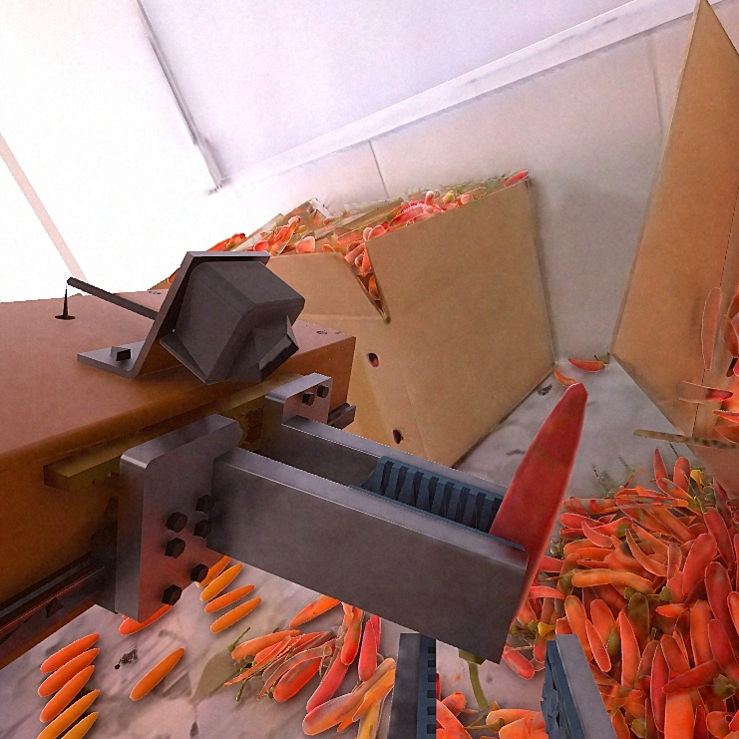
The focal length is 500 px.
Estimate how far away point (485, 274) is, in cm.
55.4
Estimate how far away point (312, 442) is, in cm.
13.4
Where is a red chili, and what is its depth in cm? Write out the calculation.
Position in the image: (548, 466)
Edge pixels: (506, 492), (558, 512)
Apparent size = √((558 − 506)² + (512 − 492)²) = 56 px
Actual size ≈ 1.1 cm
Distance from the camera = focal length × actual size / apparent size = 500 × 1.1 / 56 = 9.8 cm
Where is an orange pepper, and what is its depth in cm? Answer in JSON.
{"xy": [64, 699], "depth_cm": 41.5}
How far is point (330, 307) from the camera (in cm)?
49.3
